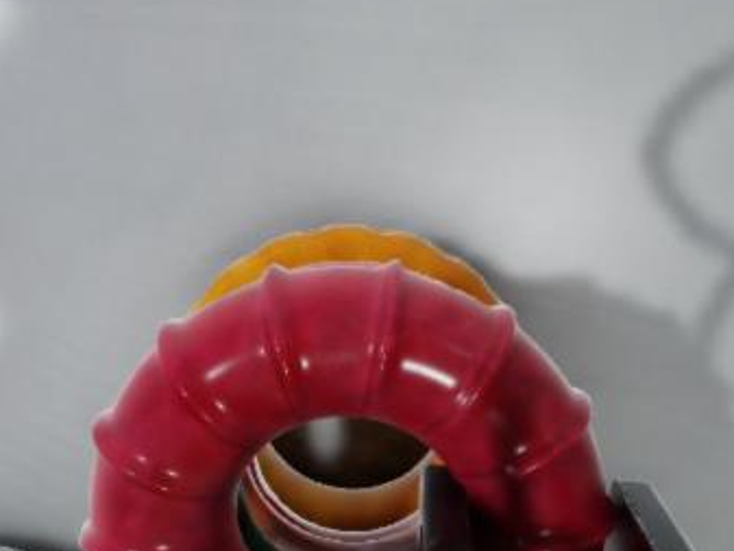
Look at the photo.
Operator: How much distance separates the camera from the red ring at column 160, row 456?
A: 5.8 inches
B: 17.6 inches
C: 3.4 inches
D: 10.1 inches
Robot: A
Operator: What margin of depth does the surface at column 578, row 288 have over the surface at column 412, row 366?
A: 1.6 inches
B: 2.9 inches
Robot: B
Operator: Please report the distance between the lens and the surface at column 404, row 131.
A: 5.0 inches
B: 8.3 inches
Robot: B
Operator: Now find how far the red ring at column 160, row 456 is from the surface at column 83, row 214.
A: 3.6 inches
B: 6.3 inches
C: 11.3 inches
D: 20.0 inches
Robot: A
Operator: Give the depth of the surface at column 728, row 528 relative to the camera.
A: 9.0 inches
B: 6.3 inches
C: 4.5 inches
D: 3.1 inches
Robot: A
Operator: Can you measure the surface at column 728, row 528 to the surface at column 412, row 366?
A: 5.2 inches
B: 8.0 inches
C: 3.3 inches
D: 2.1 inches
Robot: A
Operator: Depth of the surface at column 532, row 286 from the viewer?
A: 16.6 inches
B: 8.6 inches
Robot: B
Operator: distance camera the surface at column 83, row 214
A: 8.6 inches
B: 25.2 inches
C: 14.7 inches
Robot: A
